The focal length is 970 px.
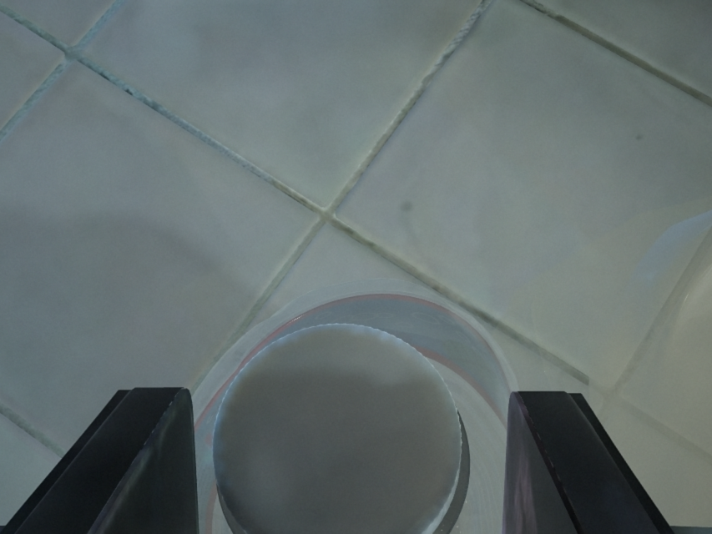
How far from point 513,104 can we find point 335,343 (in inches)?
9.80

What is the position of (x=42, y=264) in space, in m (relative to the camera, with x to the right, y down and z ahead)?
(-0.104, -0.001, 0.325)

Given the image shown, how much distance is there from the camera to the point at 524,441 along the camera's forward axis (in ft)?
0.29

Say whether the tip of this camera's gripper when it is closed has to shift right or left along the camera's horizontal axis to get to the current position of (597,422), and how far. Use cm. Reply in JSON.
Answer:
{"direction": "right", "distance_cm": 2.3}

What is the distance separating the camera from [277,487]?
10.2cm

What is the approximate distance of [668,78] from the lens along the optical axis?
0.34 meters

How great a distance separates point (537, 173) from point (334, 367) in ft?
0.78

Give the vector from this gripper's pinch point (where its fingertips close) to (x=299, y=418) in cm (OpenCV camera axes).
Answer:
(-0.6, -0.6, 0.2)

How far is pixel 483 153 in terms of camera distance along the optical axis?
0.33m

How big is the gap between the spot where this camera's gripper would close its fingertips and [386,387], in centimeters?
1.1

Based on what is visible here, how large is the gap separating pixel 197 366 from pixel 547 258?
120mm

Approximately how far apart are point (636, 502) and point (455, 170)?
266 mm

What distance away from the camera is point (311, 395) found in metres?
0.10

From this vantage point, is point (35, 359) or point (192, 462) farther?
point (35, 359)

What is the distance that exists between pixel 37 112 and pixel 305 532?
278mm

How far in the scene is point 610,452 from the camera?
0.08m

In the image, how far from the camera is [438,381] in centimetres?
10.5

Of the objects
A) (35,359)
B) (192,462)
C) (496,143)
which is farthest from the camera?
(496,143)

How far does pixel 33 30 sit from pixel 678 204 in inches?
9.32

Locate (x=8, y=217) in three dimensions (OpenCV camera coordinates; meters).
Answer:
(-0.117, -0.017, 0.330)

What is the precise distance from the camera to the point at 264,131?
0.34 m

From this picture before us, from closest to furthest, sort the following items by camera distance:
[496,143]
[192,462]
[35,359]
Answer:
[192,462] → [35,359] → [496,143]

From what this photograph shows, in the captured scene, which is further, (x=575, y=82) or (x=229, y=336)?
(x=575, y=82)

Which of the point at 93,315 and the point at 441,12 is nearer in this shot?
the point at 93,315

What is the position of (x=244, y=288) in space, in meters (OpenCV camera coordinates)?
(-0.037, 0.007, 0.320)

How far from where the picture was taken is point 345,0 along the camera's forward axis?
1.165 ft

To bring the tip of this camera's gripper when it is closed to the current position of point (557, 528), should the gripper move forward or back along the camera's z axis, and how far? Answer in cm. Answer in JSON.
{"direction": "back", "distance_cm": 2.9}
